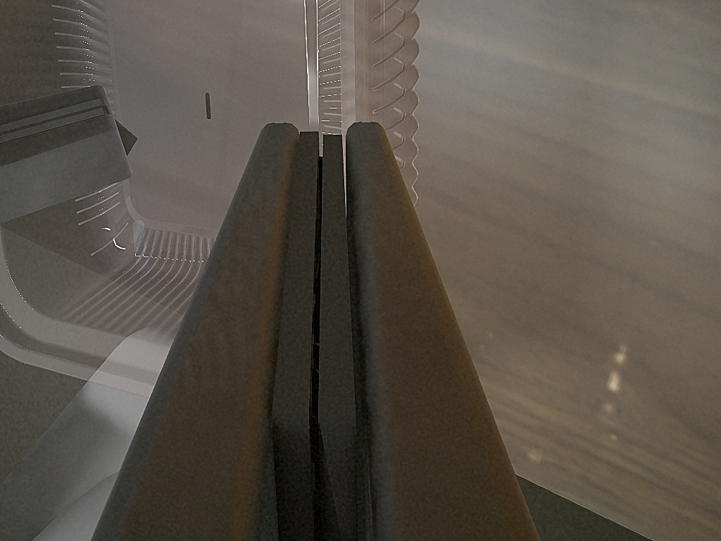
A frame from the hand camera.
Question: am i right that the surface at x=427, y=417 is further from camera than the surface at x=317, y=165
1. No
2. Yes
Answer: 1

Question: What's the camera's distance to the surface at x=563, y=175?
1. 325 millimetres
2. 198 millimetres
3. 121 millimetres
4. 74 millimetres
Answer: 2

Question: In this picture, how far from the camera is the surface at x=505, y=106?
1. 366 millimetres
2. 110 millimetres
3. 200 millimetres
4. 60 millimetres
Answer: 3

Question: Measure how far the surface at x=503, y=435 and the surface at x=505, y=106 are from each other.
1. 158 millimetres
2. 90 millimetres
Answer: 2

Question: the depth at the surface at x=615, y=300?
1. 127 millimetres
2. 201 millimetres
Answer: 2

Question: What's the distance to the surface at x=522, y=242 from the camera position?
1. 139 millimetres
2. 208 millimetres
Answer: 2

